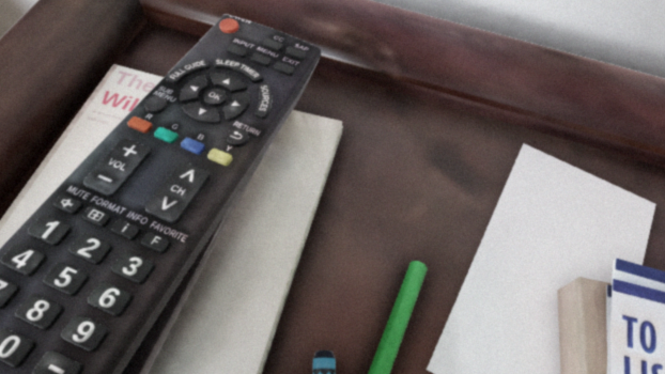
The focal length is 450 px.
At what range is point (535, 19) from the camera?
0.851 ft

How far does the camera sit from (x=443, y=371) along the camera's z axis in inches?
6.80

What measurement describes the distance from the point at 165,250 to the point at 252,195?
67 millimetres

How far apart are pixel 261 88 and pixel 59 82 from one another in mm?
109

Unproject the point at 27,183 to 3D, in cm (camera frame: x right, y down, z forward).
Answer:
(-13.4, -0.2, 20.0)

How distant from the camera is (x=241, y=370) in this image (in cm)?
16.5

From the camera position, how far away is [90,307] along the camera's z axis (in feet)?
0.42

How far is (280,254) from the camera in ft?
0.62

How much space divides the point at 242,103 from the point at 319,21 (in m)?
0.09

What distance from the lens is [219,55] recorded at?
0.19 meters

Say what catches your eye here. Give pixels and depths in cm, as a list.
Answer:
- black remote control (73, 273): 13.1 cm
- white paper card (585, 232): 20.7 cm

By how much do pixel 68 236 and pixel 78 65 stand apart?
0.12 metres

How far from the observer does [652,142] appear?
222 mm

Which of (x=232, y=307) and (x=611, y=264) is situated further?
(x=611, y=264)

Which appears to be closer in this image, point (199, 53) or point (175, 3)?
point (199, 53)

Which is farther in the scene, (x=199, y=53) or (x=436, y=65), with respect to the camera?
(x=436, y=65)

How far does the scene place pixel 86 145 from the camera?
0.694 feet

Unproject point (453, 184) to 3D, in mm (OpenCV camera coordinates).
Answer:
(60, -1, 219)
